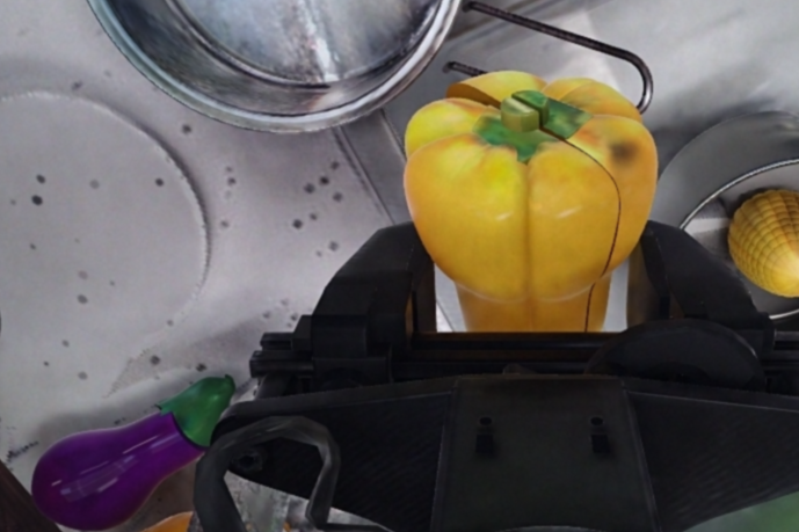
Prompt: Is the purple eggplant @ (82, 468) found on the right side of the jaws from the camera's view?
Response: no

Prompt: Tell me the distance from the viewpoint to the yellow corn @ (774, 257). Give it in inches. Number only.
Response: 11.5

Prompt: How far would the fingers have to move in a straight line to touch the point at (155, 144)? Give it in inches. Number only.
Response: 5.4

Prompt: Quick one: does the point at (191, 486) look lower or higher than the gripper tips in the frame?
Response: lower

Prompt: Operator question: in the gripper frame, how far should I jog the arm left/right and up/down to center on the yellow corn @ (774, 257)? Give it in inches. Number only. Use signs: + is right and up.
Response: +3.4, -1.5

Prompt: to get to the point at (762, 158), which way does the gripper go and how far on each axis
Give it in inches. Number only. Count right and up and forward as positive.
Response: +2.8, +0.1, +2.8

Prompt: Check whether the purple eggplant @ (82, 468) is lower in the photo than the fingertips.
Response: yes

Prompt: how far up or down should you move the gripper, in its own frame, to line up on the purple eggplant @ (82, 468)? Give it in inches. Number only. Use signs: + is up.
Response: -3.8

